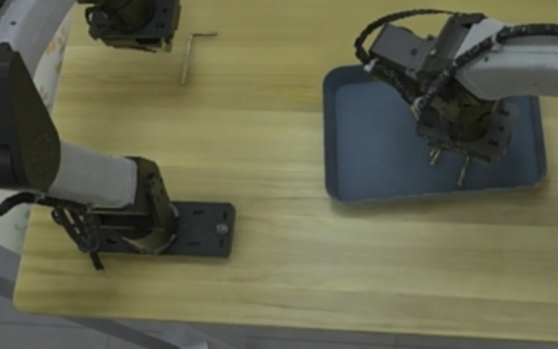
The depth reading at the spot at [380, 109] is 116 centimetres.
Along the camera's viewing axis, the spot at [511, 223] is 107 centimetres out.
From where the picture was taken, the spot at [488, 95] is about 82 centimetres away.
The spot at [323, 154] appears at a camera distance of 116 centimetres.
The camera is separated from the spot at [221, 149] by 120 centimetres.
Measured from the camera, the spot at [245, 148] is 119 centimetres away.
